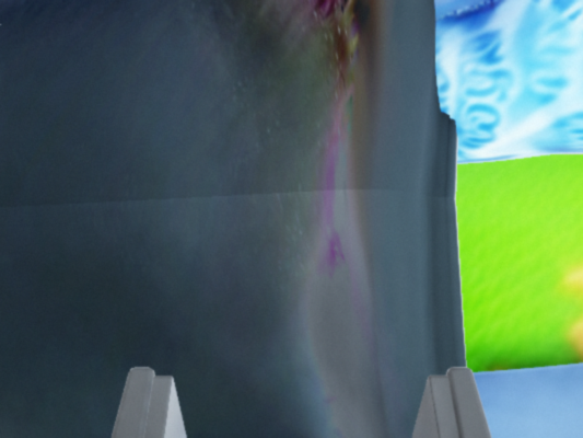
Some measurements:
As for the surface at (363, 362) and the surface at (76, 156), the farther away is the surface at (76, 156).
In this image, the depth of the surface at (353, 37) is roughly 7.5 in.
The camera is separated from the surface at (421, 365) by 7.3 in.
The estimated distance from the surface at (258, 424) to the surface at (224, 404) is 0.5 in.
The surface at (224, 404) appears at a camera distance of 8.2 in.
